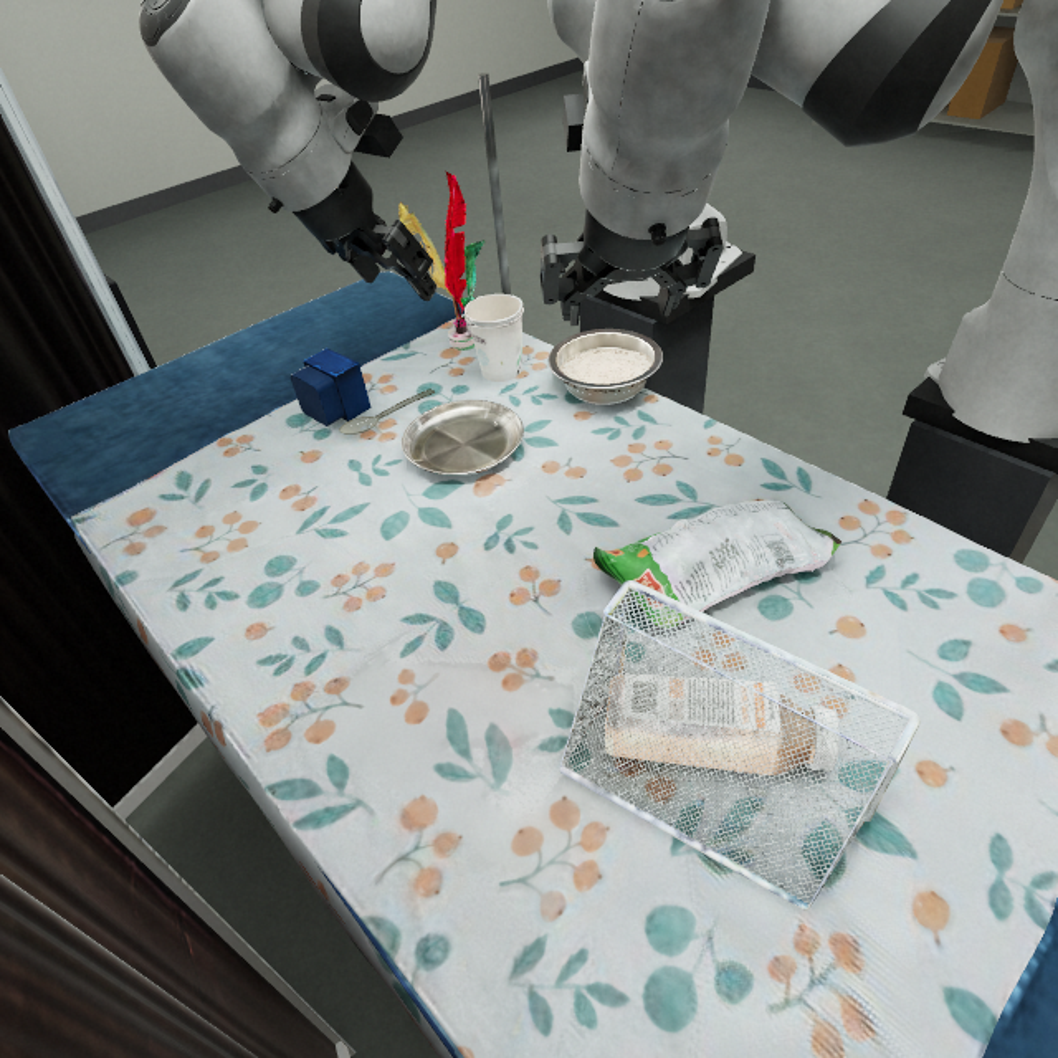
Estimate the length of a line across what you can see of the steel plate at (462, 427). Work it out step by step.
Physical size ≈ 13.6 cm
Edge pixels: (402, 438), (521, 438)
Size in pixels = 521 - 402 = 119 px
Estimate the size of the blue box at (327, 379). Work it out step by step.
Physical size ≈ 8.4 cm
Edge pixels: (318, 352), (340, 417)
Size in pixels = sqrt((340 - 318)^2 + (417 - 352)^2) = 69 px
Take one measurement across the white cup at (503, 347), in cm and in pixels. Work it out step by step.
Physical size ≈ 5.8 cm
Edge pixels: (476, 352), (522, 344)
Size in pixels = sqrt((522 - 476)^2 + (352 - 344)^2) = 47 px
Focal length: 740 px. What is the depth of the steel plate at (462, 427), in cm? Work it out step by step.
Distance from the camera = focal length * physical size / size in pixels = 740 * 13.6 / 119 = 84.6 cm
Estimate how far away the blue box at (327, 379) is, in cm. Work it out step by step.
Distance from the camera = focal length * physical size / size in pixels = 740 * 8.4 / 69 = 90.1 cm
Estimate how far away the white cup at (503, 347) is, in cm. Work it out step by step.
Distance from the camera = focal length * physical size / size in pixels = 740 * 5.8 / 47 = 91.3 cm
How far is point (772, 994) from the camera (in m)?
0.425
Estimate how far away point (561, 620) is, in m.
0.639
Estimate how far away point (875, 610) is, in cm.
61.8
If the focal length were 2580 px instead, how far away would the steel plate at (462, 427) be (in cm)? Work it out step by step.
Distance from the camera = focal length * physical size / size in pixels = 2580 * 13.6 / 119 = 294.9 cm
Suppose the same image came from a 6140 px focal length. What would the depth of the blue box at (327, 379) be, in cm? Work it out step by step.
Distance from the camera = focal length * physical size / size in pixels = 6140 * 8.4 / 69 = 747.5 cm
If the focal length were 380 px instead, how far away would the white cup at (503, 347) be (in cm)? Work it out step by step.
Distance from the camera = focal length * physical size / size in pixels = 380 * 5.8 / 47 = 46.9 cm
